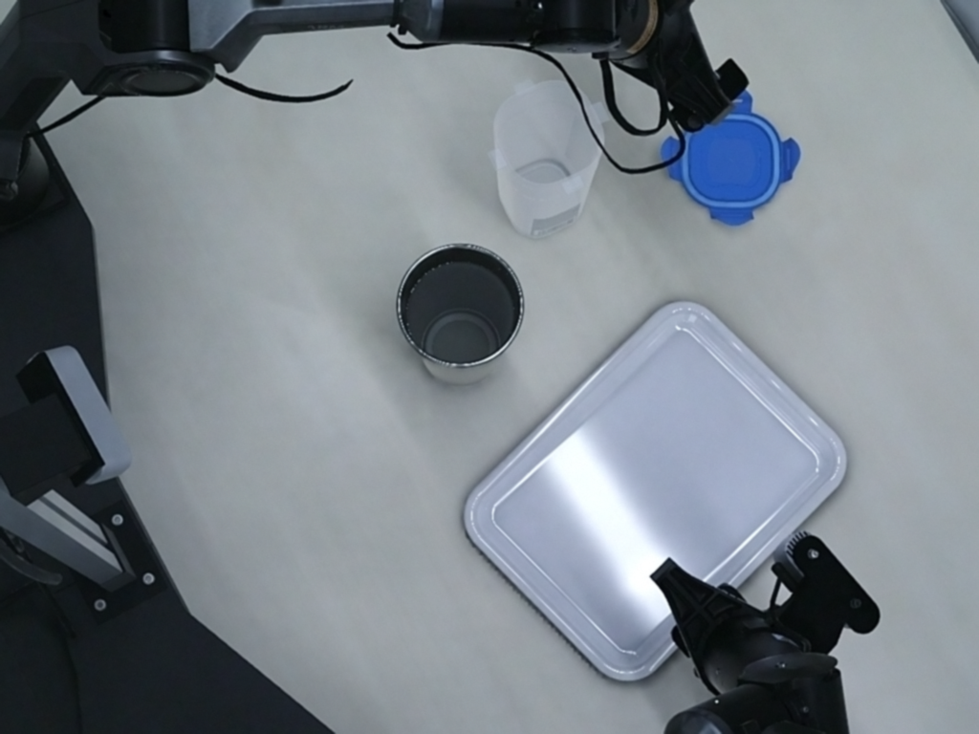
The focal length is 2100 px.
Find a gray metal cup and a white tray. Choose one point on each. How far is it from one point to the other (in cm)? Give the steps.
Gray metal cup: pixel (439, 292), depth ≈ 153.2 cm
White tray: pixel (699, 497), depth ≈ 161.9 cm
Offset in the image plane ≈ 25.1 cm
Depth offset = 161.9 − 153.2 = 8.7 cm
Total distance = √(offset in the image plane² + depth offset²) = √(25.1² + 8.7²) = 26.6 cm
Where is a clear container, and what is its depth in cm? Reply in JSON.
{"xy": [547, 120], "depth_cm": 158.8}
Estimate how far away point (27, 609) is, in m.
1.578
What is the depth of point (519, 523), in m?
1.614
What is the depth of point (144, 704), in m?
1.550
